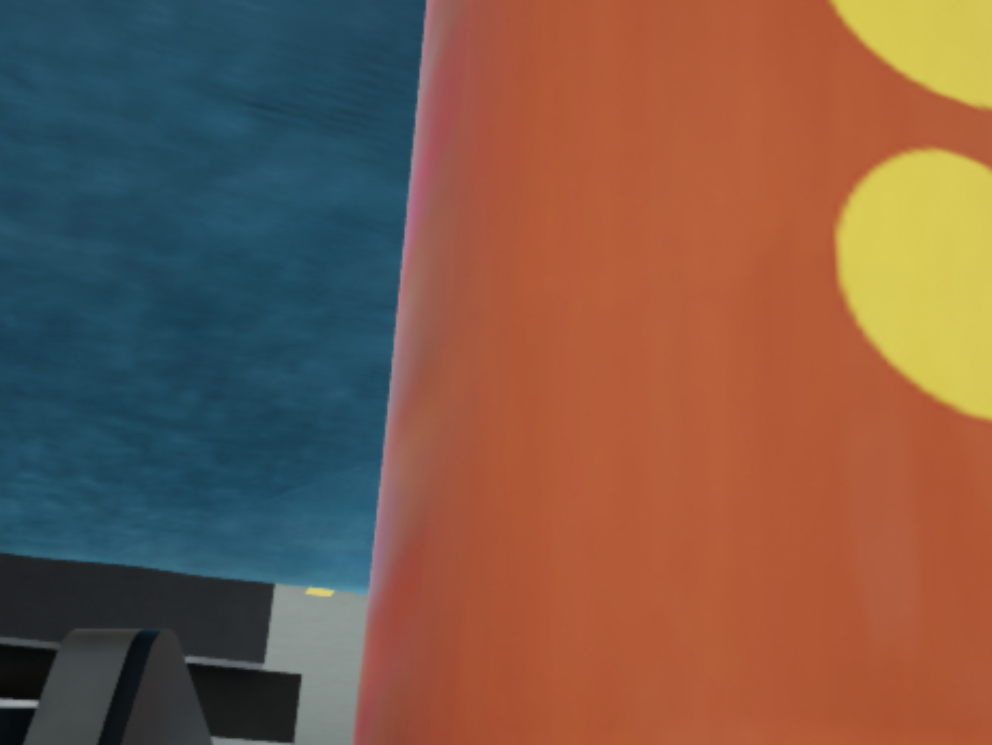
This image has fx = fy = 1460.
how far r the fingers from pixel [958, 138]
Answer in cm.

4.4 cm.

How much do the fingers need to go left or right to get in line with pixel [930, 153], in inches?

0.5 in right.

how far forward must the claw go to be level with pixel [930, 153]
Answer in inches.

0.4 in.

